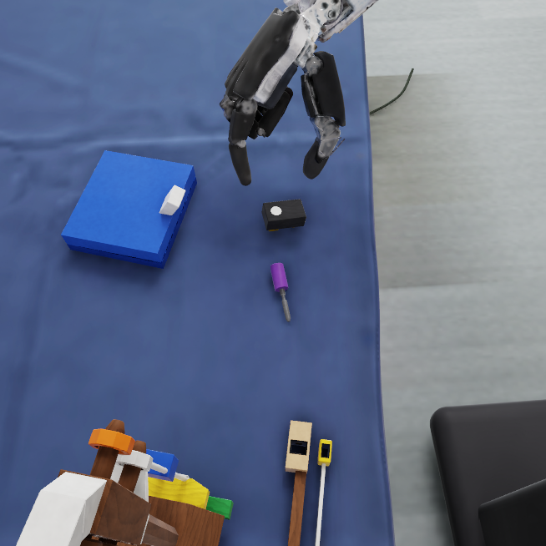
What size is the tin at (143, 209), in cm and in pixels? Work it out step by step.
Real size ≈ 10.6 cm
Edges: (80, 197), (183, 218)
Size in the image = √((183 - 80)² + (218 - 197)²) = 105 px
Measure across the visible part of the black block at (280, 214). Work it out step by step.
Real size ≈ 4.3 cm
Edges: (263, 218), (304, 210)
Size in the image = √((304 - 263)² + (218 - 210)²) = 42 px
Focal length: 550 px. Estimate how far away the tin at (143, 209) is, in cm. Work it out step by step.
Depth = focal length · real size / size in the image = 550 · 10.6 / 105 = 55.5 cm
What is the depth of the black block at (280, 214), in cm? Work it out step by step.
Depth = focal length · real size / size in the image = 550 · 4.3 / 42 = 56.3 cm
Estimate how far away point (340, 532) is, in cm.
43.2
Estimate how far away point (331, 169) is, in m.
0.62
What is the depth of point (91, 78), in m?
0.69
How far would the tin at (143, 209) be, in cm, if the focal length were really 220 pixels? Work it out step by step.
Depth = focal length · real size / size in the image = 220 · 10.6 / 105 = 22.2 cm
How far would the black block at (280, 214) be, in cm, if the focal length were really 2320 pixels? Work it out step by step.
Depth = focal length · real size / size in the image = 2320 · 4.3 / 42 = 237.5 cm
